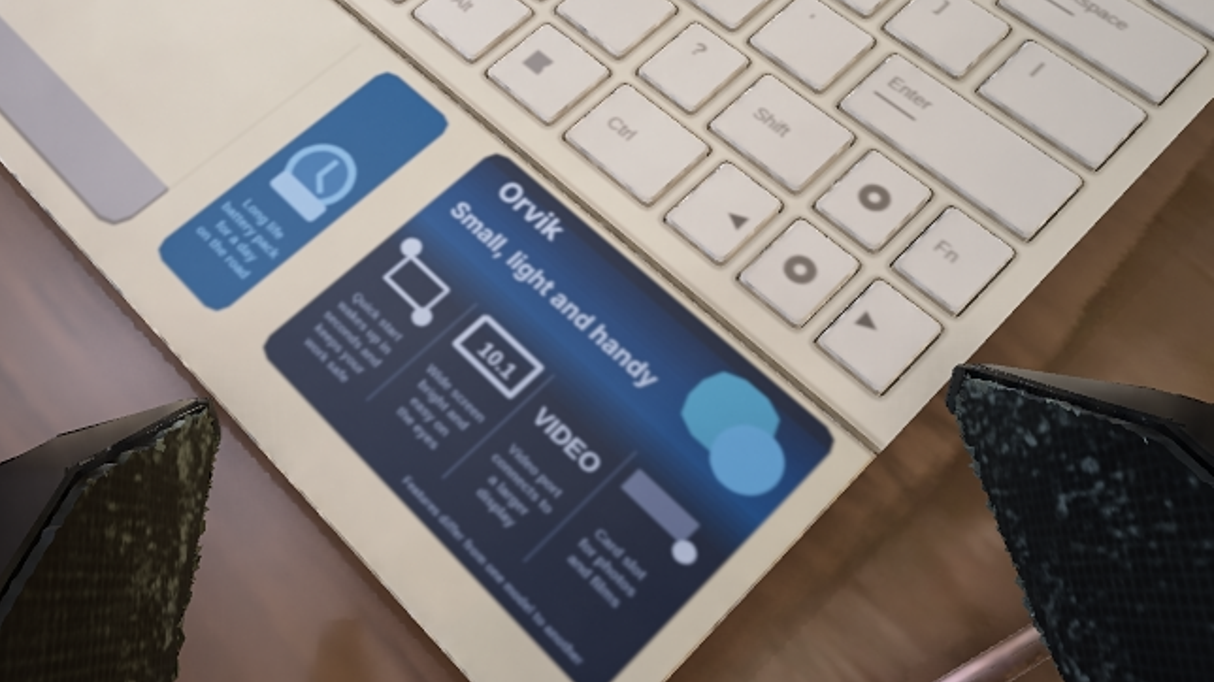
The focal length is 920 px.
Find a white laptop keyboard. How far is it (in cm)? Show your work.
Location: (973, 142)
Opposite edges: (867, 78), (1055, 212)
Apparent size = sqrt((1055 - 867)^2 + (212 - 78)^2) = 231 px
True size ≈ 3.4 cm
Depth = focal length * true size / apparent size = 920 * 3.4 / 231 = 13.5 cm
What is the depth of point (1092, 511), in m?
0.079
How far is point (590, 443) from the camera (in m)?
0.123
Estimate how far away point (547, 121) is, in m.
0.141
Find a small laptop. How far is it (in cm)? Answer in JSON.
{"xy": [408, 332], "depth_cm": 13.0}
